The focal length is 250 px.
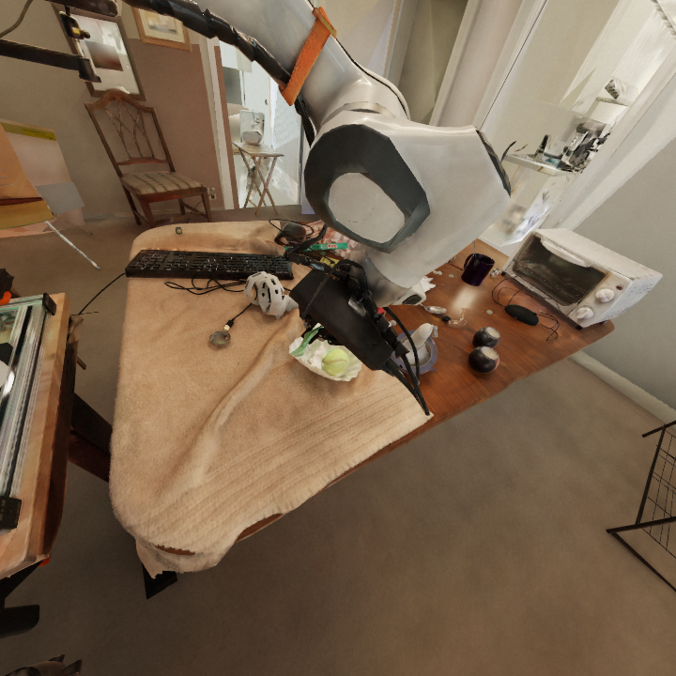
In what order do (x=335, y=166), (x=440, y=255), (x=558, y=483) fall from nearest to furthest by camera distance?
(x=335, y=166)
(x=440, y=255)
(x=558, y=483)

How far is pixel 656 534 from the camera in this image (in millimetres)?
1194

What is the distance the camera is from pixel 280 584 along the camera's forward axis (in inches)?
35.62

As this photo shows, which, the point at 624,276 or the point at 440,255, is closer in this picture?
the point at 440,255

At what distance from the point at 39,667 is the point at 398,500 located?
45.28 inches

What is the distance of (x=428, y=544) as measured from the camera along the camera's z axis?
1042mm

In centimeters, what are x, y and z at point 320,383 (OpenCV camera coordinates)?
(-3.8, 9.5, 55.1)

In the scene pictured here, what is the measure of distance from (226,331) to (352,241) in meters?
0.624

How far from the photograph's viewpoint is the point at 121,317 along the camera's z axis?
1557 millimetres

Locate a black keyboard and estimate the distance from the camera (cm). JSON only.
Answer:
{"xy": [178, 264], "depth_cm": 73.0}

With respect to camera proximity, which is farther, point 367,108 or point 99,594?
point 99,594

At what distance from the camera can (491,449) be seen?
135.2 centimetres

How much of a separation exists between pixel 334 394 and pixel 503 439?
133.6 centimetres

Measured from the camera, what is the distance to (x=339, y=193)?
0.641ft

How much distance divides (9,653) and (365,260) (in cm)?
142.0

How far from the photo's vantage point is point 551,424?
151.3cm

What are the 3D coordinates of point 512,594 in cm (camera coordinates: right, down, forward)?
(65.6, 96.1, 97.8)

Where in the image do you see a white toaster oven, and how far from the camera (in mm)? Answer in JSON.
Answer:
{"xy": [576, 264], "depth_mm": 788}

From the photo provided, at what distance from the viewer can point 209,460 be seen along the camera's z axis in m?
0.419
